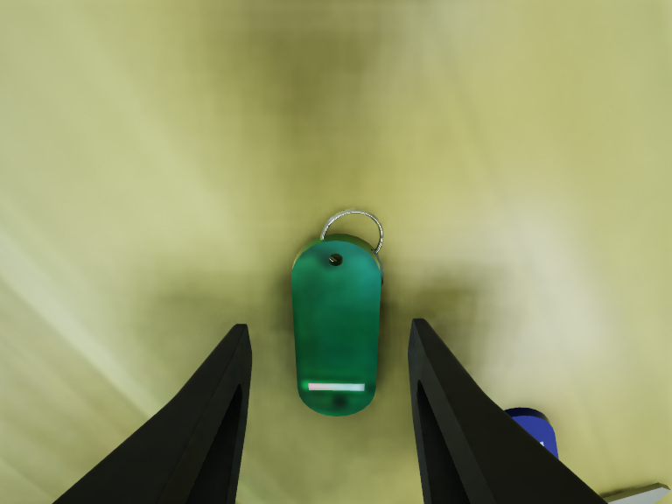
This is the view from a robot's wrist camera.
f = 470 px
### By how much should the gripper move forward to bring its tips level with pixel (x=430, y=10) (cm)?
approximately 2.0cm

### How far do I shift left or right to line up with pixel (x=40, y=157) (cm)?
left 6.7cm

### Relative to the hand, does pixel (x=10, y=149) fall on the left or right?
left

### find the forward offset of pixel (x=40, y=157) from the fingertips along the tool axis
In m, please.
approximately 0.016m

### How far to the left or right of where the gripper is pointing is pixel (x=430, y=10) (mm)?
right 21mm

